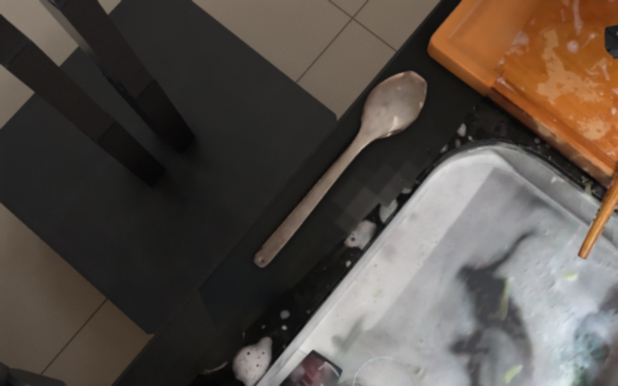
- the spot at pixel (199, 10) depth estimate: 1.57 m
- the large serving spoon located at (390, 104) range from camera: 0.82 m
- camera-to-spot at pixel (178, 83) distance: 1.54 m
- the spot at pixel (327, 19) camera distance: 1.83 m
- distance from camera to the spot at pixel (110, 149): 1.21 m
